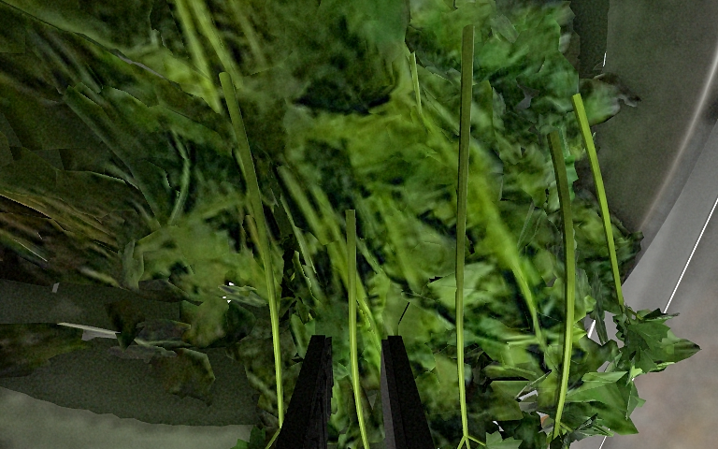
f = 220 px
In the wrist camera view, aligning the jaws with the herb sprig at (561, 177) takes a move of 90 millimeters right and 87 millimeters up.
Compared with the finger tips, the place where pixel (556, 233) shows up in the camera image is higher.
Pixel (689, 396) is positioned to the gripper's right.
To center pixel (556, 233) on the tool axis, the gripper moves 92 millimeters right and 62 millimeters up.
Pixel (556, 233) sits 111 millimeters from the gripper's fingertips.
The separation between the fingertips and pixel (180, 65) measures 148 millimeters.
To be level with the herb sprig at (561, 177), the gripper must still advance 11 millimeters.
